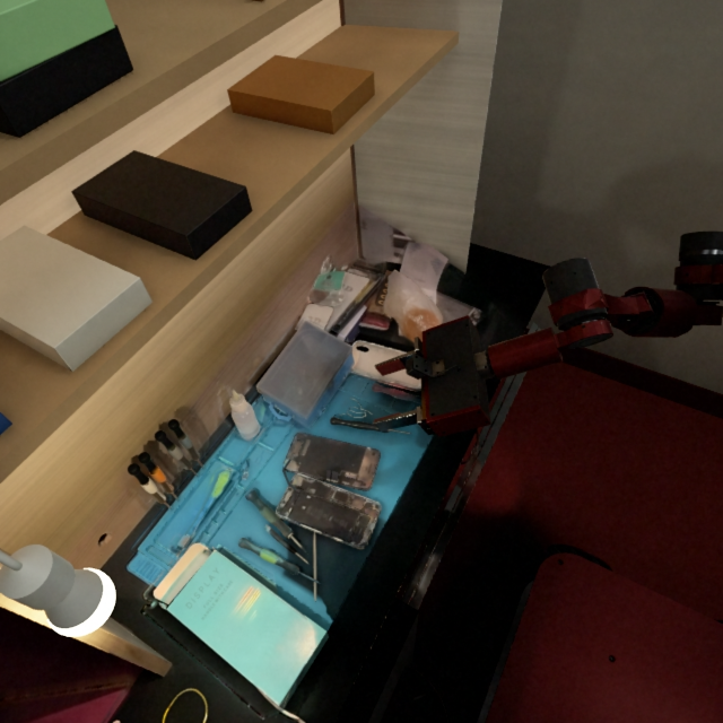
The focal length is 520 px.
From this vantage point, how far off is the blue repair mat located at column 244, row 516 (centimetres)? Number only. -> 82
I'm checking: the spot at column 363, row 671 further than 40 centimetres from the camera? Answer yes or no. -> yes
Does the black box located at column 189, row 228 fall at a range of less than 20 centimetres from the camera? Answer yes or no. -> no
